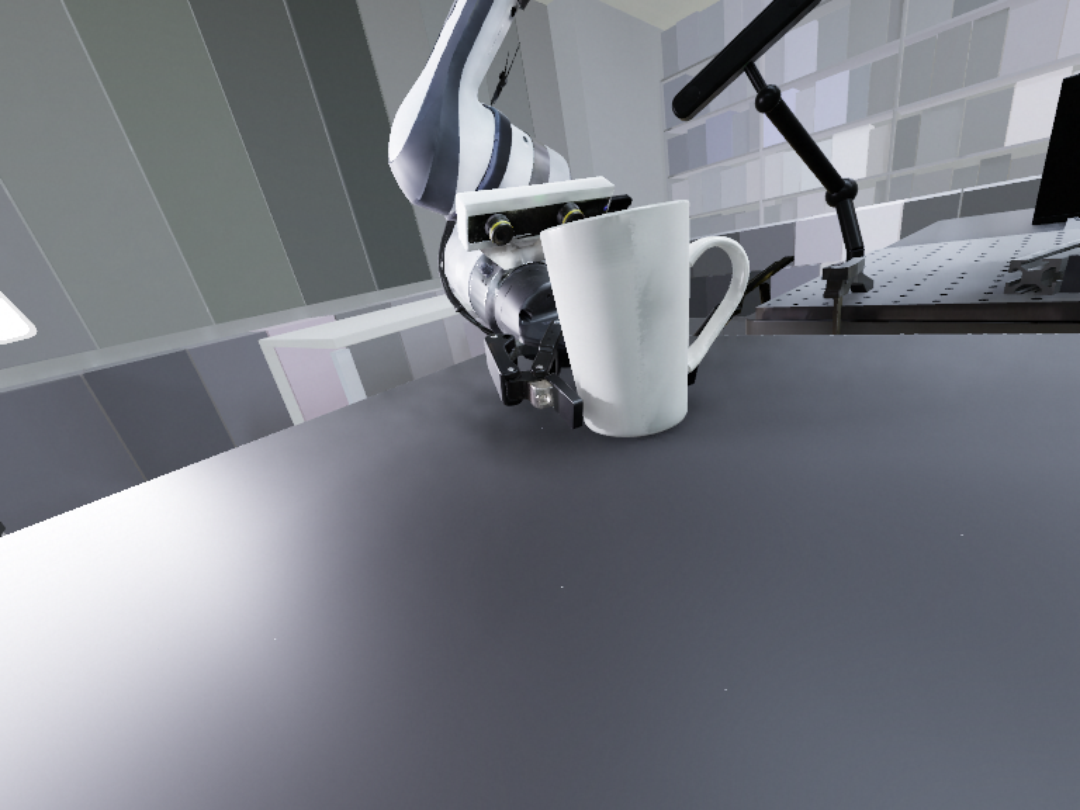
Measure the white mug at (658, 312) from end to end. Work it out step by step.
Actual span ≈ 12.4 cm
Edge pixels: (635, 208), (683, 417)
Apparent span = √((683 - 635)² + (417 - 208)²) = 214 px
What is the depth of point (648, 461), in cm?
21.7
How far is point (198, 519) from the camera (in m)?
0.256
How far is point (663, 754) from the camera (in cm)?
9.5
